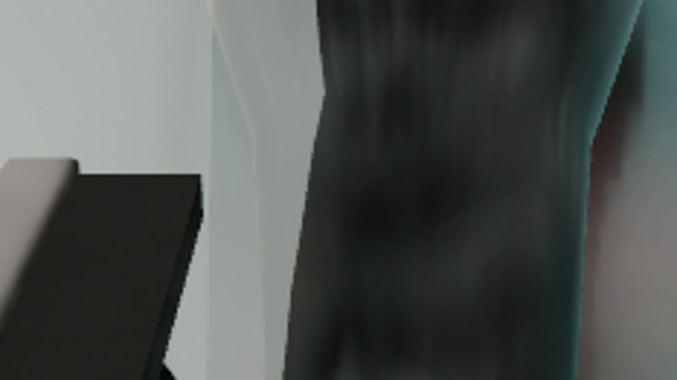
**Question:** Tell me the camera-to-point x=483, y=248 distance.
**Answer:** 12.3 centimetres

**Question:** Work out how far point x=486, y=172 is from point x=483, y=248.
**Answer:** 0.5 centimetres

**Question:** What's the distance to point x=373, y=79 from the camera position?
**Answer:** 12.6 centimetres

